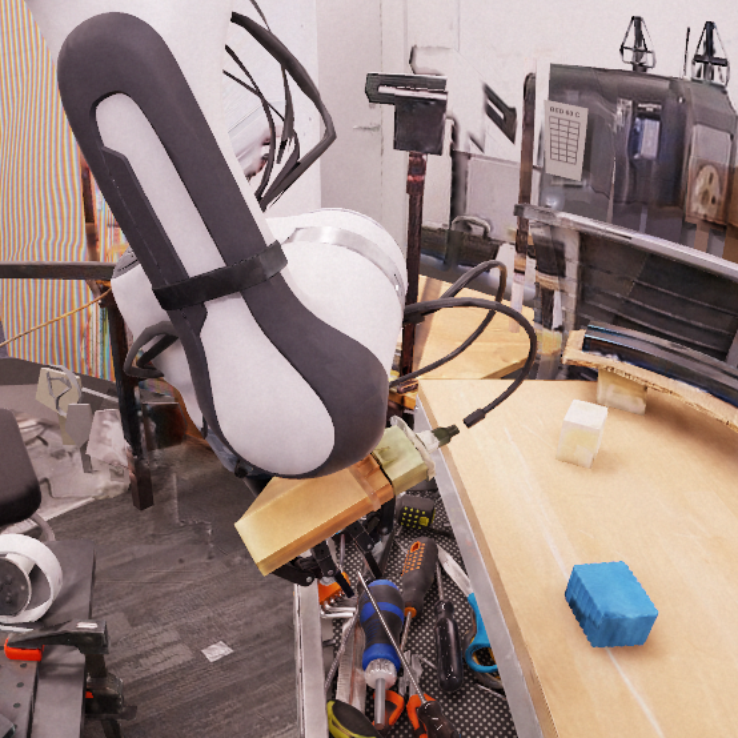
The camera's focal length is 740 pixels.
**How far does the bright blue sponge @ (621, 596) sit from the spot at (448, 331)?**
105.9 cm

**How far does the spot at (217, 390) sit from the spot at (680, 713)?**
36.0 cm

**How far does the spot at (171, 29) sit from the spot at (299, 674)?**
45.8 cm

